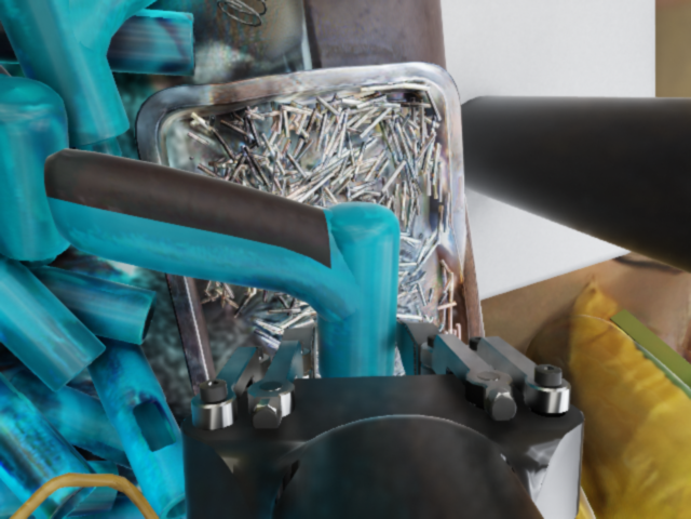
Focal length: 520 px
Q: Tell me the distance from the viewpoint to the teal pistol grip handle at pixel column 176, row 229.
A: I'd estimate 17.7 cm.
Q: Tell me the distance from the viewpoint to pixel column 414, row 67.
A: I'd estimate 28.6 cm.
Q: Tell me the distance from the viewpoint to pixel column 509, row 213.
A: I'd estimate 77.1 cm.
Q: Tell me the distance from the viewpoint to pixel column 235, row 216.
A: I'd estimate 18.1 cm.
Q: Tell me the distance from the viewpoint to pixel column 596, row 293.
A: I'd estimate 116.8 cm.
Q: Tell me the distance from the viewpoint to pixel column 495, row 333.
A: I'd estimate 113.5 cm.
